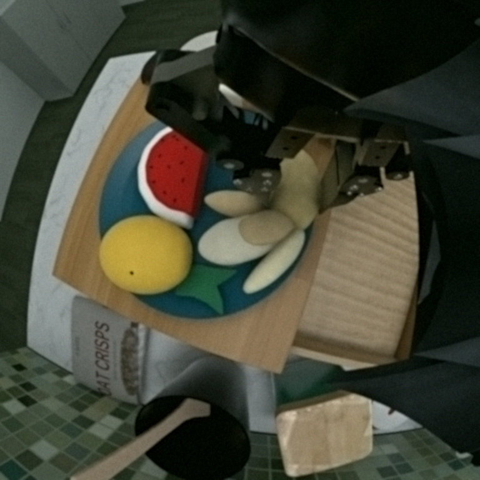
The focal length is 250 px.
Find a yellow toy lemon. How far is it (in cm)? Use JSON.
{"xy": [135, 246], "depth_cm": 20.5}
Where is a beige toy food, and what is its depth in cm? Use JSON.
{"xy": [223, 243], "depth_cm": 18.5}
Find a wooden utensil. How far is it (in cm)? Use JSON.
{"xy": [141, 445], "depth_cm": 19.1}
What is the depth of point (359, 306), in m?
0.340
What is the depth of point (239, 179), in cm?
12.7
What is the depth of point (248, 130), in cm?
11.0
